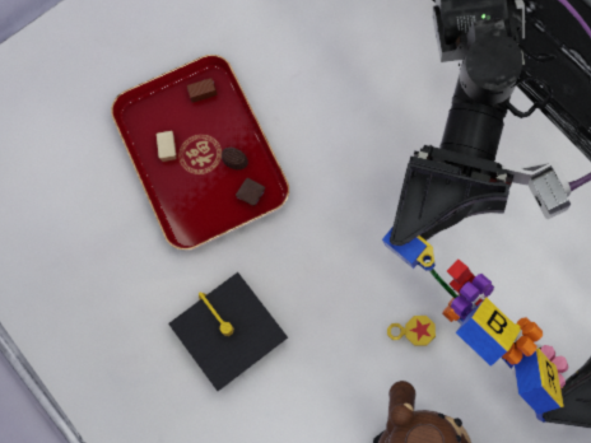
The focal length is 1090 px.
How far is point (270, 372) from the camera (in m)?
1.307
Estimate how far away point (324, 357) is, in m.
1.311
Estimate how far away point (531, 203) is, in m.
1.371
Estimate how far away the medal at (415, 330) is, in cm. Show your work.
Actual size ≈ 5.8 cm
Edges: (387, 330), (435, 330)
Apparent size = 435 - 387 = 48 px
Distance = focal length · actual size / apparent size = 1090 · 5.8 / 48 = 131.7 cm
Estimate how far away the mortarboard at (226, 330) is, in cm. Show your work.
Actual size ≈ 11.1 cm
Edges: (198, 293), (253, 365)
Apparent size = √((253 - 198)² + (365 - 293)²) = 91 px
Distance = focal length · actual size / apparent size = 1090 · 11.1 / 91 = 133.0 cm
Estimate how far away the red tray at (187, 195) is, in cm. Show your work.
Actual size ≈ 16.9 cm
Edges: (139, 179), (259, 123)
Apparent size = √((259 - 139)² + (179 - 123)²) = 132 px
Distance = focal length · actual size / apparent size = 1090 · 16.9 / 132 = 139.6 cm
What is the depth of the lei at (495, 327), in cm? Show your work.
Actual size ≈ 14.8 cm
Edges: (452, 281), (562, 399)
Apparent size = √((562 - 452)² + (399 - 281)²) = 161 px
Distance = focal length · actual size / apparent size = 1090 · 14.8 / 161 = 100.2 cm
